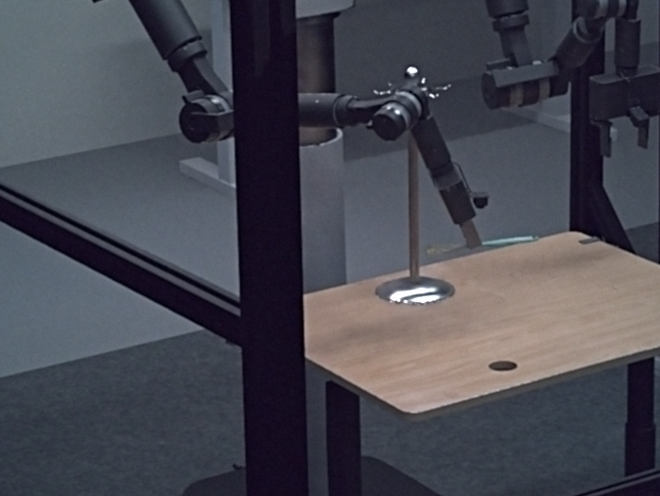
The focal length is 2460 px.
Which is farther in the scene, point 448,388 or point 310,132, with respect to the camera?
point 310,132

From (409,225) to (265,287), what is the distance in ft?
5.097

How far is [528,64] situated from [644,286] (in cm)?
51.5

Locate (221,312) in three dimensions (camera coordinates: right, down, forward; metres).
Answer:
(-0.137, 0.082, 3.102)

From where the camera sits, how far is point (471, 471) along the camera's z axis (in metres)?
5.276

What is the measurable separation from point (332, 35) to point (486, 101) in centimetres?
33.8

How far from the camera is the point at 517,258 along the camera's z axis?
4715mm

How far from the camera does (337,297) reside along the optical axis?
178.60 inches

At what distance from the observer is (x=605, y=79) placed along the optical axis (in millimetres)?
4531

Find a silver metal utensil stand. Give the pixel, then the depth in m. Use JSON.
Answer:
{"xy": [390, 291], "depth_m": 4.529}

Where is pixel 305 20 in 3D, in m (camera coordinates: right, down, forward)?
(-0.045, -0.427, 4.614)

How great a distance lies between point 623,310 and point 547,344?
0.725 feet

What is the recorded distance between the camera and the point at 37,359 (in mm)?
6039

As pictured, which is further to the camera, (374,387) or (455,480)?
(455,480)

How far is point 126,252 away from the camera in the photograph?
11.042 ft

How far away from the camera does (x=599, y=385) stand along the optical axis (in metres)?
5.730

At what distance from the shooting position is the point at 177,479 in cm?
529.2
